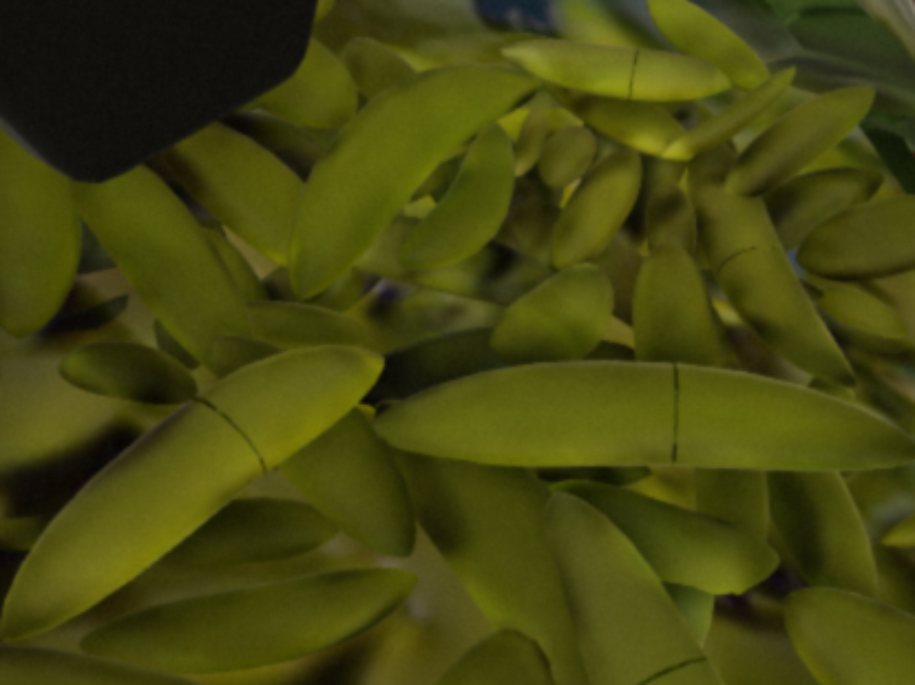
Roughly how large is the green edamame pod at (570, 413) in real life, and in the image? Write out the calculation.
Physical size ≈ 2.8 cm
Edges: (382, 413), (674, 413)
Apparent size = 674 - 382 = 292 px
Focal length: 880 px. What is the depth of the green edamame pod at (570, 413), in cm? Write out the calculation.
Distance from the camera = focal length × physical size / apparent size = 880 × 2.8 / 292 = 8.4 cm
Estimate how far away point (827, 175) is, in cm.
12.4
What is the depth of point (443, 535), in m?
0.08
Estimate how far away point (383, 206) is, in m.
0.10
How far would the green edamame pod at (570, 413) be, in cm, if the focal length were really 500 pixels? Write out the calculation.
Distance from the camera = focal length × physical size / apparent size = 500 × 2.8 / 292 = 4.8 cm
